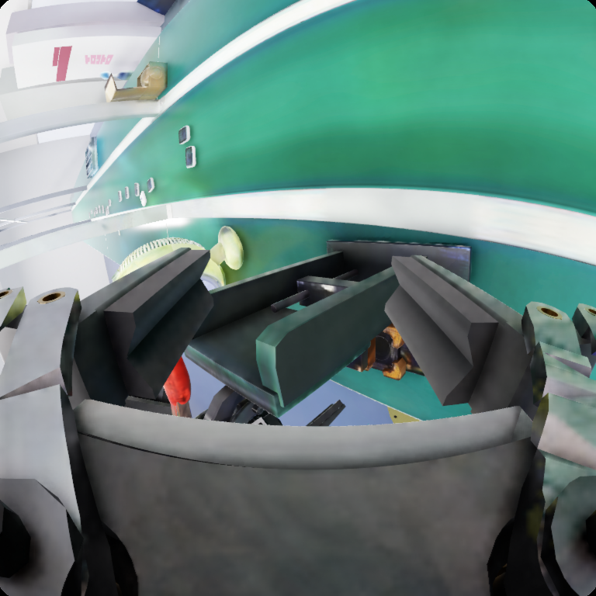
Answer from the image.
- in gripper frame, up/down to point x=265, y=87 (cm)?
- Estimate: 20.1 centimetres up.
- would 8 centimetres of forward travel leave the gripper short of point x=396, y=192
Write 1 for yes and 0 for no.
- 1
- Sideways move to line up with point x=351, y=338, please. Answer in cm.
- 3.3 centimetres to the right, more or less.
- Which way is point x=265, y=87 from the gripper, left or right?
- Left, that's it.
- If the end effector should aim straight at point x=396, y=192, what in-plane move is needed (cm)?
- I'd say 10.8 centimetres to the right and 3.2 centimetres up.
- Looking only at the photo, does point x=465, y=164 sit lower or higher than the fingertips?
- In the photo, point x=465, y=164 appears higher than the fingertips.
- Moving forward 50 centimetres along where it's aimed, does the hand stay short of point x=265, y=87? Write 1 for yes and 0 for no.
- 0
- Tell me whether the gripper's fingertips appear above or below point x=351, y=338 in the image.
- In the image, the gripper's fingertips are above point x=351, y=338.
